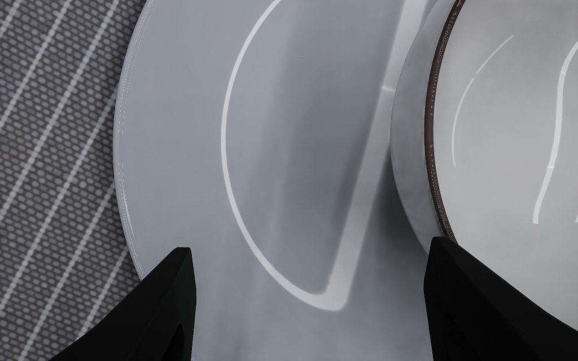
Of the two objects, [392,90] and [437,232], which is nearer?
[437,232]

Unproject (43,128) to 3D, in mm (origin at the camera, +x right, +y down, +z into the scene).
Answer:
(-77, -16, 176)

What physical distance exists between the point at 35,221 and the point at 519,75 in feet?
0.541

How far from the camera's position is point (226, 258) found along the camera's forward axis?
0.175 meters

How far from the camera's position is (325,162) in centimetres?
18.4

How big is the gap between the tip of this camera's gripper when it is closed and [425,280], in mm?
24

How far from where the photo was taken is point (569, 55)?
0.616 ft

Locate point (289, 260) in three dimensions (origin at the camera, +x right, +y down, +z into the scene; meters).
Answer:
(0.000, 0.026, 0.182)

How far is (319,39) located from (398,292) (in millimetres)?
88

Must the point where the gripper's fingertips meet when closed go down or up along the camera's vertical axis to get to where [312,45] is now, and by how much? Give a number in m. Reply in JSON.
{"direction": "up", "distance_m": 0.061}

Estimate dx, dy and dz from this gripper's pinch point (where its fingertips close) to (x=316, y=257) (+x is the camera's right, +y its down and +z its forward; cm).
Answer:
(0.5, 0.8, 7.0)

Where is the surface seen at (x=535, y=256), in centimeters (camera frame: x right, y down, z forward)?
(8.0, 2.5, 18.2)

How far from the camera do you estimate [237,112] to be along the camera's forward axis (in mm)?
178

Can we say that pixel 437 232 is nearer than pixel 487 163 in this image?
Yes

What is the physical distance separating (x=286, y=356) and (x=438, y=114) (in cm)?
9.2

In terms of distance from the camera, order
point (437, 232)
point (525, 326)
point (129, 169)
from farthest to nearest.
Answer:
point (129, 169) > point (437, 232) > point (525, 326)

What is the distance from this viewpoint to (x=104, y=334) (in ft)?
0.250

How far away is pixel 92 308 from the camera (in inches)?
7.05

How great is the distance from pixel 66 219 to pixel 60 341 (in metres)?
0.039

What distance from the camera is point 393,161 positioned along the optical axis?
0.147m

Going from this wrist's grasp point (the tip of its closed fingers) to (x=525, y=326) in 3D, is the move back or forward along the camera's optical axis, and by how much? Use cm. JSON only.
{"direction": "back", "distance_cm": 4.0}

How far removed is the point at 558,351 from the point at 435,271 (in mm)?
40

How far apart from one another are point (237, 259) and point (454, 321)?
0.292ft

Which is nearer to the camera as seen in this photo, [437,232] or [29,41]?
[437,232]

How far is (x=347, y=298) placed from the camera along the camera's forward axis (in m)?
0.186

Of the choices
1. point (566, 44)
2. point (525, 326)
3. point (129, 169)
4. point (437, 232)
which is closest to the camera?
point (525, 326)

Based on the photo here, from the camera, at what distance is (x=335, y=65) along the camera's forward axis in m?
0.184
